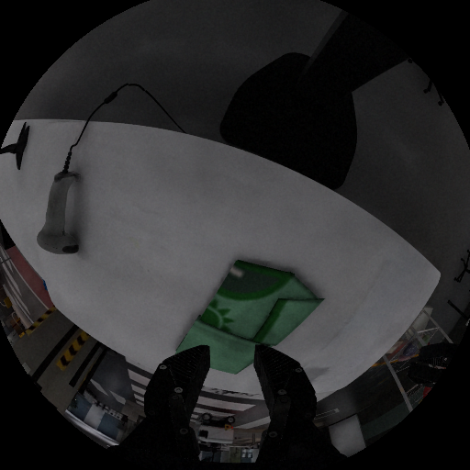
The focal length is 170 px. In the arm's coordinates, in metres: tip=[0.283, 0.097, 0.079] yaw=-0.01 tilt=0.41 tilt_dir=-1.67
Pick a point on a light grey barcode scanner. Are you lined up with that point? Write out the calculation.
Light grey barcode scanner: at (54, 218)
Spot straight below the gripper: (236, 287)
Offset right in the picture ≈ -0.306 m
Offset up in the picture ≈ 0.120 m
Picture right, in the arm's axes = (cos(yaw), sin(yaw)) = (cos(-0.01), sin(-0.01)) = (1.000, -0.010)
Picture up, in the arm's axes = (-sin(yaw), cos(yaw)) = (0.010, 1.000)
Move = offset right · picture right + offset up · picture up = -0.306 · (1.000, -0.010) + 0.120 · (0.010, 1.000) = (-0.305, 0.123) m
Target = tip + move = (0.283, 0.097) + (-0.305, 0.123) = (-0.022, 0.220) m
Distance to move = √((-0.305)² + 0.123²) = 0.329 m
Lined up (within 0.02 m)? 0.329 ≥ 0.02, so no
